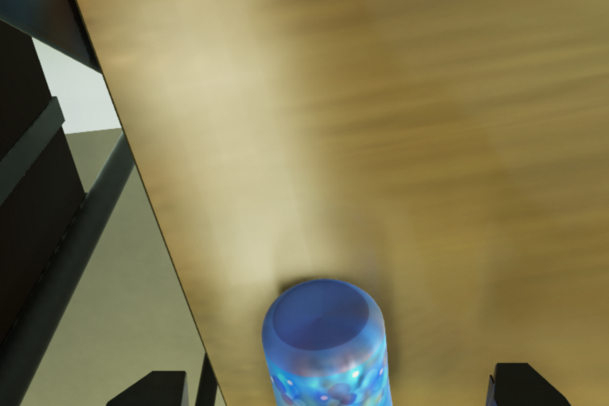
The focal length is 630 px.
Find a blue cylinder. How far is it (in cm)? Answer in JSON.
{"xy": [328, 341], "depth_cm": 10.3}
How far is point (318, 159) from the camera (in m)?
0.108
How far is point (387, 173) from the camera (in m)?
0.109
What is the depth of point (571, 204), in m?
0.112
